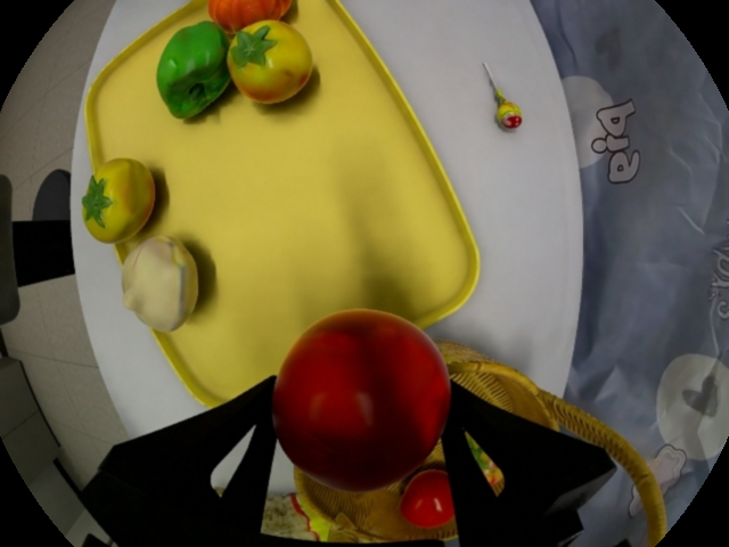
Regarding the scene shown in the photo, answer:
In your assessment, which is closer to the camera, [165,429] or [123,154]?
[165,429]

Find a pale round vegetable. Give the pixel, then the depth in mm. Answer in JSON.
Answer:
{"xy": [148, 294], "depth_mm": 149}

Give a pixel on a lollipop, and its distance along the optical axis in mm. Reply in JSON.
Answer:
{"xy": [505, 113], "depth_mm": 201}

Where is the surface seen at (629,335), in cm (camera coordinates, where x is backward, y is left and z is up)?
(-21.3, -31.6, -7.4)

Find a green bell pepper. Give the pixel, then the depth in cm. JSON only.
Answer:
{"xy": [181, 83], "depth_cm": 14.0}

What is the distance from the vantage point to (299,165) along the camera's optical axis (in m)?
0.210

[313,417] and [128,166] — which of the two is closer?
[313,417]

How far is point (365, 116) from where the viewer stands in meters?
0.208

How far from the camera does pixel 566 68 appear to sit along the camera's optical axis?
0.226 meters

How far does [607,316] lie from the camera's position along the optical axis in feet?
0.794

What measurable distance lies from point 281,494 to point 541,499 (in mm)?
356

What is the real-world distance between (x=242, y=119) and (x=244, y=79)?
2.30 inches

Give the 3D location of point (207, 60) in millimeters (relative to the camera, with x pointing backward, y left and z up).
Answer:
(-136, 115, 156)

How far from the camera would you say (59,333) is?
2.876 feet

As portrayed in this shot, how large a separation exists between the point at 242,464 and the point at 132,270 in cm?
16.0

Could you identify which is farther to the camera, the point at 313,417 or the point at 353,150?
the point at 353,150

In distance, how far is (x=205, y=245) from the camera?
212mm

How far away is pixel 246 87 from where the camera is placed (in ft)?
0.496

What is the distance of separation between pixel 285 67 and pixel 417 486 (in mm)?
390

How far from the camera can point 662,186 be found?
13.4cm
